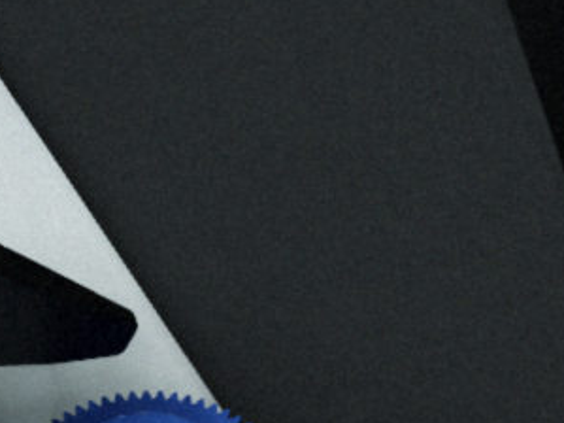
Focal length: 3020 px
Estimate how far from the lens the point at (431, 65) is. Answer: 79.0 cm
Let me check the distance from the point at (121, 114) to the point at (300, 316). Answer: 8.2 cm
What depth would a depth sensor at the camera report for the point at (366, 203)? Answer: 75.4 cm
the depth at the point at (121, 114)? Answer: 77.3 cm
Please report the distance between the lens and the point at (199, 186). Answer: 75.6 cm
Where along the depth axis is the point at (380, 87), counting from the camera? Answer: 78.3 cm
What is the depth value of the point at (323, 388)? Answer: 71.1 cm
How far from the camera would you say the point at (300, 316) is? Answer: 72.7 cm
